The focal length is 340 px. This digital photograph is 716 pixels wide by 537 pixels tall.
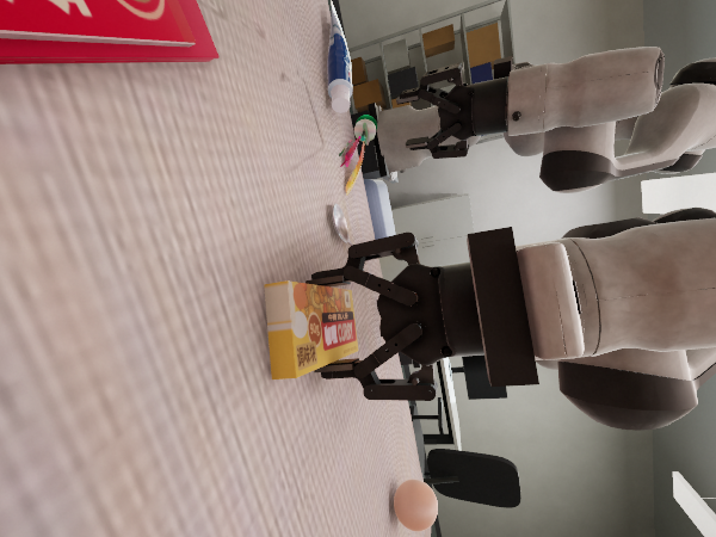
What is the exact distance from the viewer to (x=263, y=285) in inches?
9.86

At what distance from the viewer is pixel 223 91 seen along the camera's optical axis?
0.791 feet

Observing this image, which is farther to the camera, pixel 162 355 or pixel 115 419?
pixel 162 355

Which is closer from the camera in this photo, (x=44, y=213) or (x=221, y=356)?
(x=44, y=213)

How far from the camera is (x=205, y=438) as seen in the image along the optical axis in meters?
0.17

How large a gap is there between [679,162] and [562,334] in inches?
32.53

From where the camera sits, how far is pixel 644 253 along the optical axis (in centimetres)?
21.2

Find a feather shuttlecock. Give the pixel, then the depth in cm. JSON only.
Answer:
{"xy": [364, 123], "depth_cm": 58.8}

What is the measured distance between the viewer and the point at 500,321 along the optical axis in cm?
19.3

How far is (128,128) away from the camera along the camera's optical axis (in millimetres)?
161

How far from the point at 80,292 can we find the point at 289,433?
17.9 cm

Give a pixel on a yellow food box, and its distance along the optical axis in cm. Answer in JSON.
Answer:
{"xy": [302, 337], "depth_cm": 25.0}

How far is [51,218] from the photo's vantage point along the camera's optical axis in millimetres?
123

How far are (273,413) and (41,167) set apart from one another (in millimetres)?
190

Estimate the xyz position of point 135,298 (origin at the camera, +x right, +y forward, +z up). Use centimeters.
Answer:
(-10.0, 15.0, -1.4)

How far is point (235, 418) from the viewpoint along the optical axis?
19.9 cm

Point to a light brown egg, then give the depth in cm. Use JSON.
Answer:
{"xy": [419, 502], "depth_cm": 46.4}

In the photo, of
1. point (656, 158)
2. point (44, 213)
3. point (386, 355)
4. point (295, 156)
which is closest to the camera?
point (44, 213)

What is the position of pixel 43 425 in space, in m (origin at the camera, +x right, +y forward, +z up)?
(-0.105, 0.110, -0.052)

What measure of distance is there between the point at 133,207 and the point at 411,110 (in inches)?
30.91

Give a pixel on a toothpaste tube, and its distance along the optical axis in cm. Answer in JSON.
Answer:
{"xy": [341, 62], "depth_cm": 48.3}
